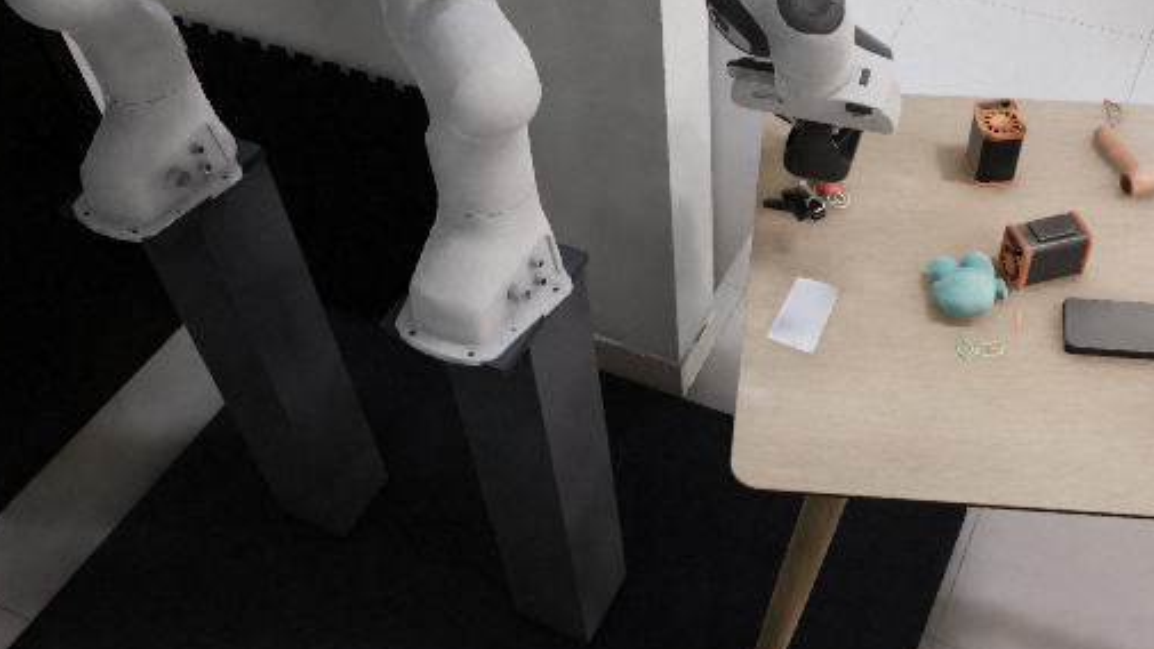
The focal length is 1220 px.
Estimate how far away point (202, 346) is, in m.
1.867
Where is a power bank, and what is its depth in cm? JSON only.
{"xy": [1139, 330], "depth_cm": 146.8}
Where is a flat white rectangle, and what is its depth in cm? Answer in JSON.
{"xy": [814, 311], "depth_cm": 151.8}
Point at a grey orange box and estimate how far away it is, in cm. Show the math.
Pixel: (1029, 243)
Opposite edges: (999, 260), (1092, 239)
Size in the image = sqrt((1092 - 999)^2 + (260 - 239)^2) = 95 px
True size: about 11.8 cm
Depth = focal length * true size / size in the image = 1220 * 11.8 / 95 = 151.5 cm
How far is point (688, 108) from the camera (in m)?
1.947
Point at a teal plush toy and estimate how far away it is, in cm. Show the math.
Pixel: (974, 295)
Opposite edges: (932, 289), (1002, 280)
Size in the image = sqrt((1002 - 932)^2 + (289 - 280)^2) = 71 px
True size: about 9.1 cm
Depth = focal length * true size / size in the image = 1220 * 9.1 / 71 = 156.4 cm
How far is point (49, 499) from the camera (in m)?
2.270
